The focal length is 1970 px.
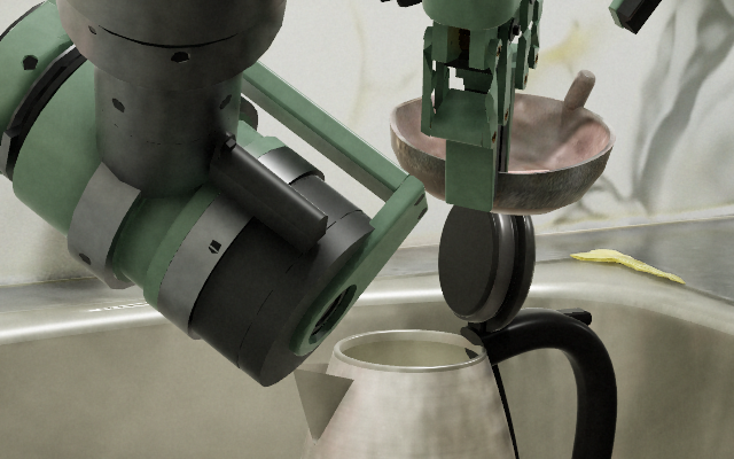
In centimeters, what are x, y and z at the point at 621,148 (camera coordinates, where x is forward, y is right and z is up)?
(148.7, 19.2, 6.1)

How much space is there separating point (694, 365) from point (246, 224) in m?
0.693

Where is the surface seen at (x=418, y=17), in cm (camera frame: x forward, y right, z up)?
(138.9, 3.6, 14.9)

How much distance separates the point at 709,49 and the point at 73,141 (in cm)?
95.6

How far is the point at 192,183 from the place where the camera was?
61.6cm

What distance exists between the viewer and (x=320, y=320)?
0.648 m

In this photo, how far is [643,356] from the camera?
1.295 meters

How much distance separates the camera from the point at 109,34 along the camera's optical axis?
529 mm

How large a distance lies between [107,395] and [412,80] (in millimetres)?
335

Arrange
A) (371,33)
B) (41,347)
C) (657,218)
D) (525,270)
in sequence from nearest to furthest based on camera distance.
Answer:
1. (525,270)
2. (41,347)
3. (371,33)
4. (657,218)

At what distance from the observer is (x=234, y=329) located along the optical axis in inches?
24.46

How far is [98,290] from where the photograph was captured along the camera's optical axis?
127.2 centimetres

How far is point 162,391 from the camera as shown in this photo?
4.053 feet

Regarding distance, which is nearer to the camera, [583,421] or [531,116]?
[531,116]

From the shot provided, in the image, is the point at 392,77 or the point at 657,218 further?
the point at 657,218

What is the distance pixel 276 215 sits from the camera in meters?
0.605

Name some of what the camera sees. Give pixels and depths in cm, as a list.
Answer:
- brown bowl (559, 147): 101.3 cm

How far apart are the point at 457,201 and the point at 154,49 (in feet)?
1.361
